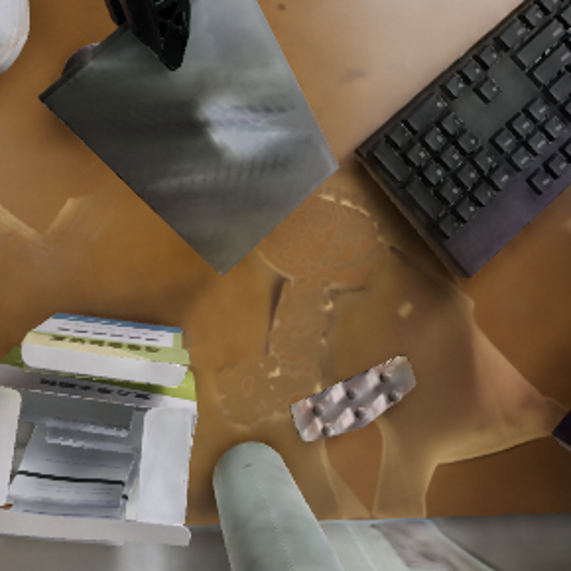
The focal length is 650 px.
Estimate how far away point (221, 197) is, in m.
0.379
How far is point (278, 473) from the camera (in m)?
0.433
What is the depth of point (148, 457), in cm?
38.4
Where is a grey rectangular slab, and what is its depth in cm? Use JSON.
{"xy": [233, 172], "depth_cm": 37.3}
